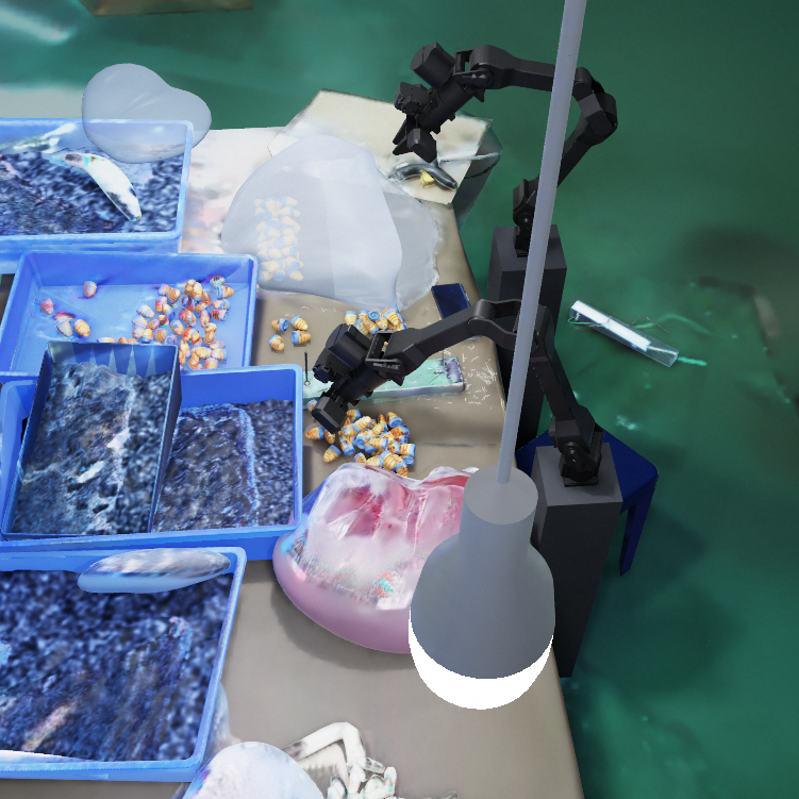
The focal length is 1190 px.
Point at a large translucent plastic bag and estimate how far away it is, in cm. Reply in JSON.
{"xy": [298, 198], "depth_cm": 247.9}
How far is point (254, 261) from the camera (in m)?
2.473
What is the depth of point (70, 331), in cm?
243.4
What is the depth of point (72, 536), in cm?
203.6
